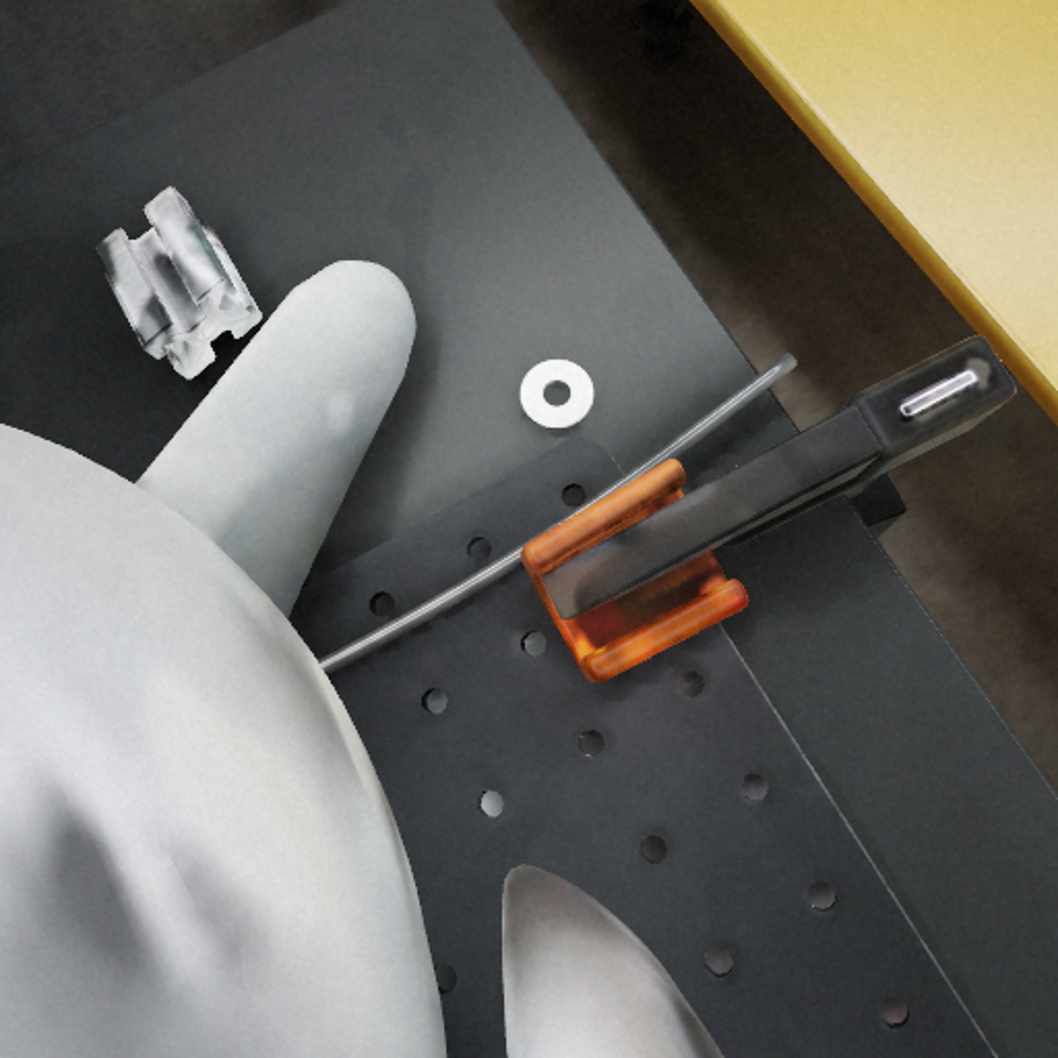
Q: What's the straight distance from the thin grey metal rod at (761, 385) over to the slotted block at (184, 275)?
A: 13.7 cm
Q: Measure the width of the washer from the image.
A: 1.8 cm
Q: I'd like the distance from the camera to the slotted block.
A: 21.9 cm
